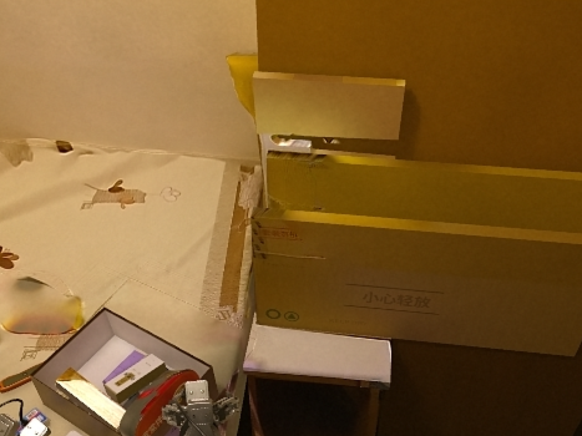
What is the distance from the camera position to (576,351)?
5.669 feet

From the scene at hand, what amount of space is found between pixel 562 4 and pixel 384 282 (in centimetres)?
72.6

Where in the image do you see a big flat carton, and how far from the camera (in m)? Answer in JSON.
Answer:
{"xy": [330, 258], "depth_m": 1.617}

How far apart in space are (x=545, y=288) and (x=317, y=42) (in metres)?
0.786

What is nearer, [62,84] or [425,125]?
[425,125]

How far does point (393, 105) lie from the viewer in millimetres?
1622

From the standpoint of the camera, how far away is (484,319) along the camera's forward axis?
169.1 centimetres

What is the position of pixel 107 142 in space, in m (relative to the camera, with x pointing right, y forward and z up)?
(-0.629, 2.313, 0.258)

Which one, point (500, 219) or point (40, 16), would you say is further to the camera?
point (40, 16)

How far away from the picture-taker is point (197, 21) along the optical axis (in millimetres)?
1979

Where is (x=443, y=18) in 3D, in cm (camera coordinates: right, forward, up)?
(33.6, 152.1, 44.2)

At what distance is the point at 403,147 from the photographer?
1.758 meters

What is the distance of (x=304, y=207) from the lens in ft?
5.973

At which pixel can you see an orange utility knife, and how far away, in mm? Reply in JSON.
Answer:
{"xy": [1, 385], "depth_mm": 1591}

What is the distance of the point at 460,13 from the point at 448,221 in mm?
539

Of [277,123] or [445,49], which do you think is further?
[277,123]

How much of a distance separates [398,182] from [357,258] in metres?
0.250

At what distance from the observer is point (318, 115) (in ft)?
5.465

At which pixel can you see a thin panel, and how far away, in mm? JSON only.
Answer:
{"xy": [380, 105], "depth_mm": 1626}

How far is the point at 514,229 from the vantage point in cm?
152.8
